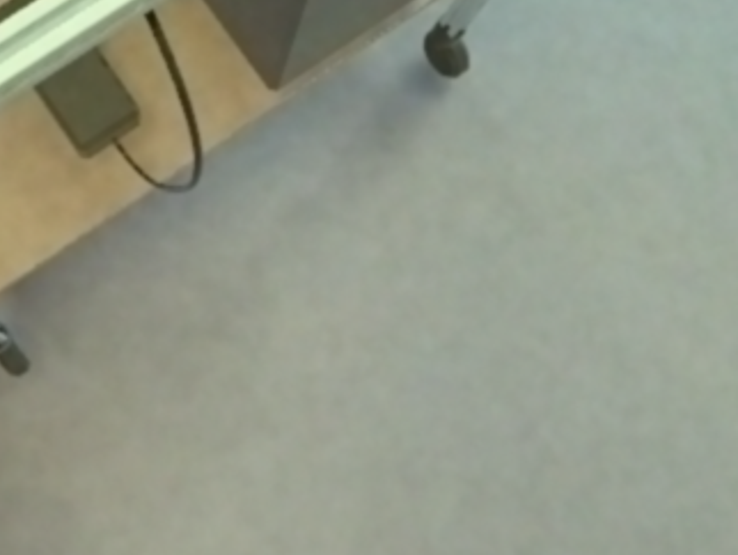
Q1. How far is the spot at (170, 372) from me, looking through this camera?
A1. 89.8 centimetres

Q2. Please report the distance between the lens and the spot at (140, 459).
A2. 88.3 centimetres

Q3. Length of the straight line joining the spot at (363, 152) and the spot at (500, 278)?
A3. 18.4 centimetres

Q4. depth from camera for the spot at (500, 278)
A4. 97.5 centimetres

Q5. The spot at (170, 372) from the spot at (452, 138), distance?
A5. 36.9 centimetres

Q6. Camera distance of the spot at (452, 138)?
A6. 98.3 centimetres

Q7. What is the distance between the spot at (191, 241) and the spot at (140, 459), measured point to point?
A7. 21.6 centimetres

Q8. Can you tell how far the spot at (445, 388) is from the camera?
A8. 95.0 centimetres

